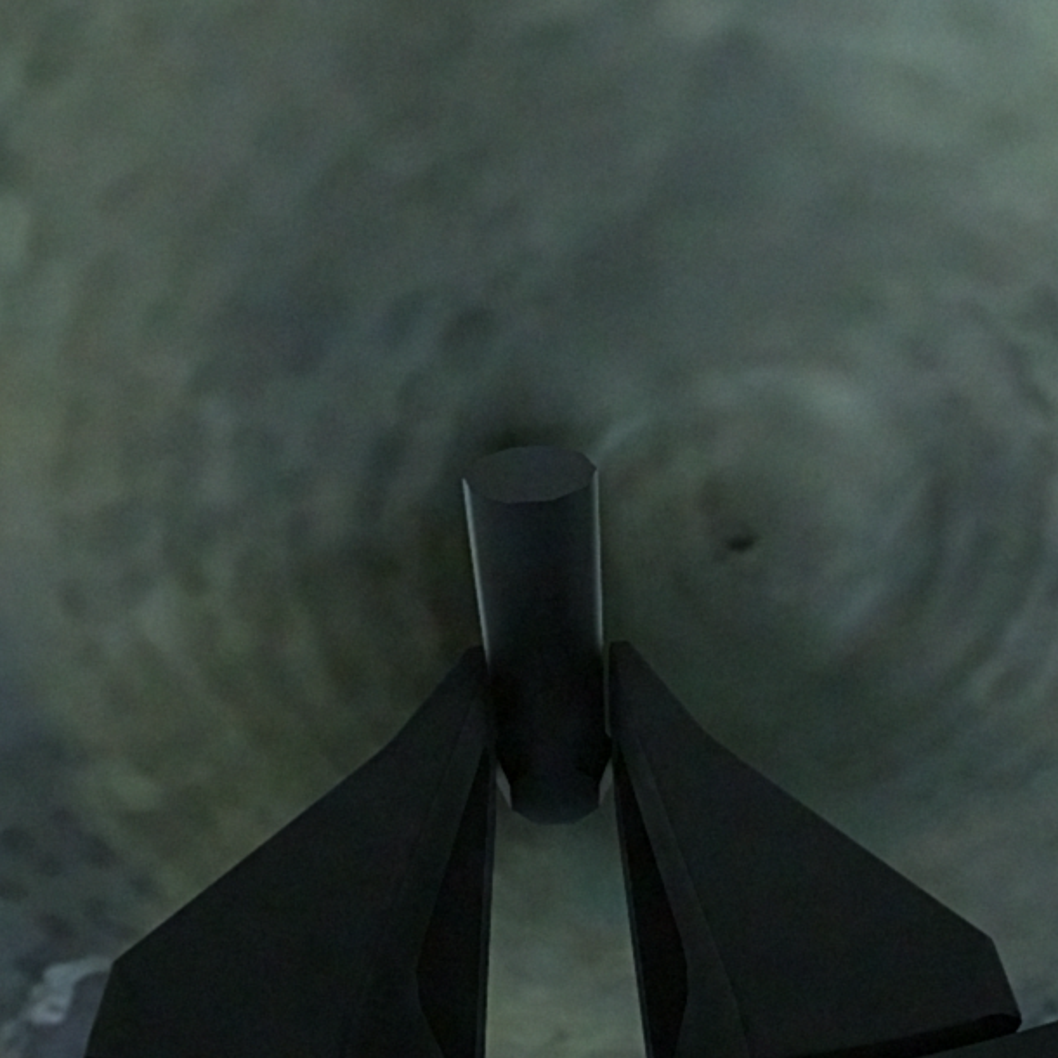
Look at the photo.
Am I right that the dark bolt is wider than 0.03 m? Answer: Nope.
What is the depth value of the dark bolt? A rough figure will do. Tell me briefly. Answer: Roughly 0.09 m.
